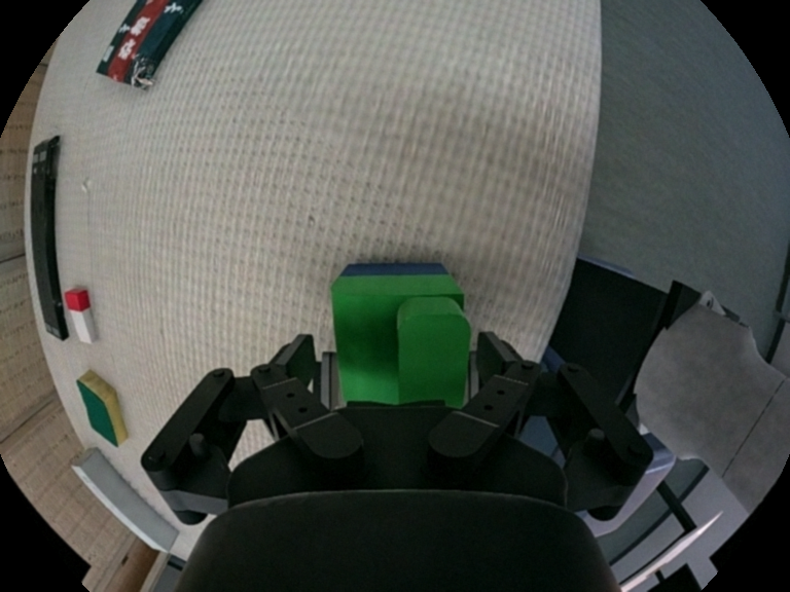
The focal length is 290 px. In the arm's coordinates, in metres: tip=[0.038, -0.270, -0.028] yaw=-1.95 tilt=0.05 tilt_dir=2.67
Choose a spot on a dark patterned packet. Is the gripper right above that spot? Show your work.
Dark patterned packet: pixel (141, 83)
Where the gripper would land: (396, 332)
Error right in the picture ≈ -0.222 m
Error up in the picture ≈ 0.212 m
Picture right, in the arm's axes = (cos(yaw), sin(yaw)) = (cos(-1.95), sin(-1.95)) = (-0.370, -0.929)
Picture up, in the arm's axes = (-sin(yaw), cos(yaw)) = (0.929, -0.370)
Move = error right × picture right + error up × picture up = -0.222 × (-0.370, -0.929) + 0.212 × (0.929, -0.370) = (0.279, 0.128) m
New position = tip + move = (0.038, -0.270) + (0.279, 0.128) = (0.317, -0.142) m
Distance to move = √(0.279² + 0.128²) = 0.307 m
Lined up (within 0.02 m)? 0.307 ≥ 0.02, so no
